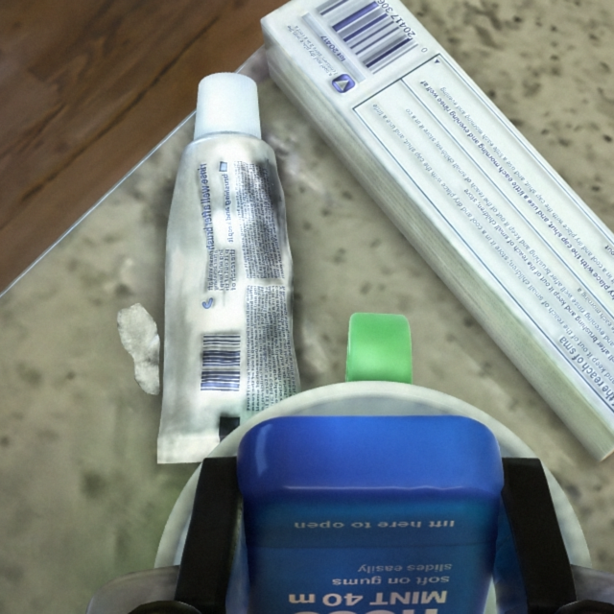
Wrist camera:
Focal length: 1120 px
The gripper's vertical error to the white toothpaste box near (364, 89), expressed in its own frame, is 0.036m up.
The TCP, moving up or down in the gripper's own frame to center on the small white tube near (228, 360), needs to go 0.025m down.
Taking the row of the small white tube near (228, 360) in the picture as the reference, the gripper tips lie below it.
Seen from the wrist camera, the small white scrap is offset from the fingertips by 0.058m to the left.
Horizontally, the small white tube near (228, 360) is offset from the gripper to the left.
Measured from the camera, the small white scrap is 0.295m away.
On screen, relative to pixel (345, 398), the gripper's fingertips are lower.
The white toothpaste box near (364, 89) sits 0.291m from the camera.
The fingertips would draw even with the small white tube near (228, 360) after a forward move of 0.100m.
